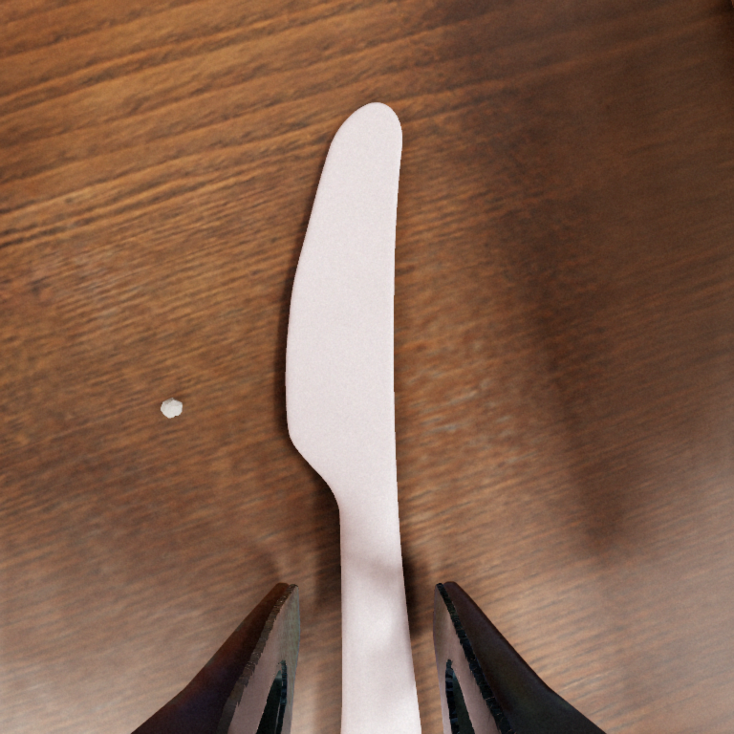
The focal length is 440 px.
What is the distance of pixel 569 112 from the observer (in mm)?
94

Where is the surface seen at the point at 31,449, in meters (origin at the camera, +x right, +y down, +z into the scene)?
(-0.070, 0.017, 0.092)

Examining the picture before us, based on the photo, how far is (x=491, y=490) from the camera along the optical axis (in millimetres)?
96

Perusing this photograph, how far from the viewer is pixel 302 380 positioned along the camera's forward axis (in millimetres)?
90

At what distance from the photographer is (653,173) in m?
0.095

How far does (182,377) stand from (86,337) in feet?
0.070

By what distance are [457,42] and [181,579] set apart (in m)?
0.128

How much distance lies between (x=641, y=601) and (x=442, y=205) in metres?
0.097

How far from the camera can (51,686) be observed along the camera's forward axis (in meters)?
0.094

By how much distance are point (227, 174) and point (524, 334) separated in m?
0.071

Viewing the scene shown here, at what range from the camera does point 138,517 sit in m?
0.093

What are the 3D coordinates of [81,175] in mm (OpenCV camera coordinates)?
(-59, -40, 91)

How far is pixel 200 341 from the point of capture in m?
0.093

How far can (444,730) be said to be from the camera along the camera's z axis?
0.259 feet

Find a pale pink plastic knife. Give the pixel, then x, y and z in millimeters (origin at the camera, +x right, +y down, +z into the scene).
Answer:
(342, 342), at (-5, -5, 89)
